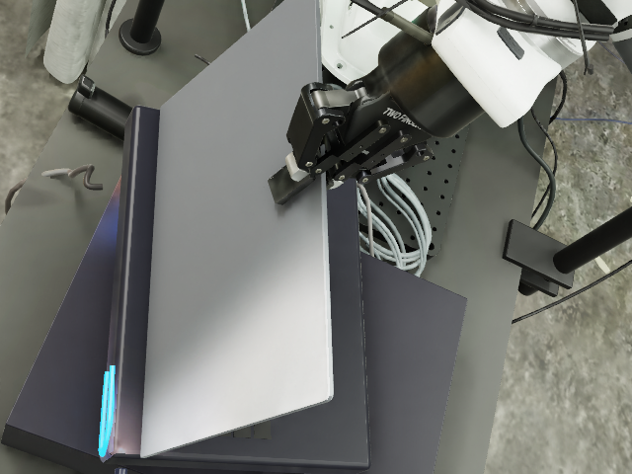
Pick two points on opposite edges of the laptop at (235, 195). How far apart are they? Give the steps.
True size ≈ 37.0 cm
Edge pixels: (235, 43), (235, 470)
Apparent size = 470 − 43 = 427 px
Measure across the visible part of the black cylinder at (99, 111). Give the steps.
True size ≈ 3.9 cm
Edge pixels: (93, 124), (110, 93)
Apparent size = √((110 − 93)² + (124 − 93)²) = 35 px
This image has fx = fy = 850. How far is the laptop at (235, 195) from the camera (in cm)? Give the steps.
Distance = focal length × true size ÷ apparent size = 850 × 37.0 ÷ 427 = 73.7 cm
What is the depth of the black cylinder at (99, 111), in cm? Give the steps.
Distance = focal length × true size ÷ apparent size = 850 × 3.9 ÷ 35 = 94.7 cm
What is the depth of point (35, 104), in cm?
201.2
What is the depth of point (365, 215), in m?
1.02
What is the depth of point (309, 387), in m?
0.55
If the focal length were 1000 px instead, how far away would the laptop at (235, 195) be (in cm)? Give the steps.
Distance = focal length × true size ÷ apparent size = 1000 × 37.0 ÷ 427 = 86.7 cm
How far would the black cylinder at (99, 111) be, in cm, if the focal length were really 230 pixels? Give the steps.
Distance = focal length × true size ÷ apparent size = 230 × 3.9 ÷ 35 = 25.6 cm
